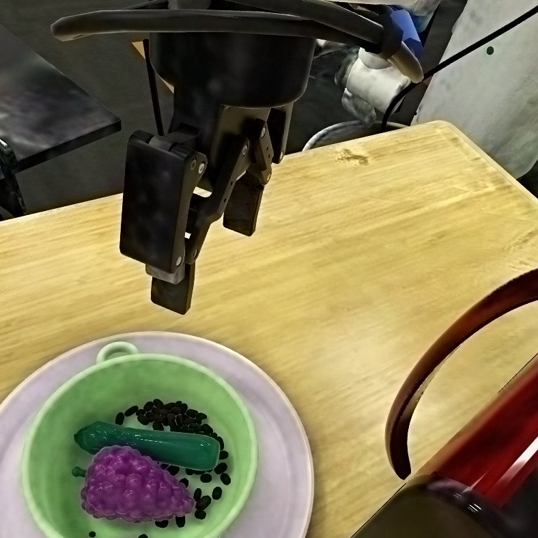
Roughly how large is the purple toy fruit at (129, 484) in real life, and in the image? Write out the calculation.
Real size ~ 6.9 cm
Opposite edges: (84, 481), (186, 488)
Apparent size = sqrt((186 - 84)**2 + (488 - 481)**2) = 102 px
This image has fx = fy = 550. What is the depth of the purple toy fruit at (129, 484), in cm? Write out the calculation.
Distance from the camera = focal length * real size / apparent size = 550 * 6.9 / 102 = 37.2 cm
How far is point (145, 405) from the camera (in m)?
0.441
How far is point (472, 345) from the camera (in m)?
0.558
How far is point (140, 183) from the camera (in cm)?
23.1
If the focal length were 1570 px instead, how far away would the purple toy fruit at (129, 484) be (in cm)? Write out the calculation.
Distance from the camera = focal length * real size / apparent size = 1570 * 6.9 / 102 = 106.2 cm
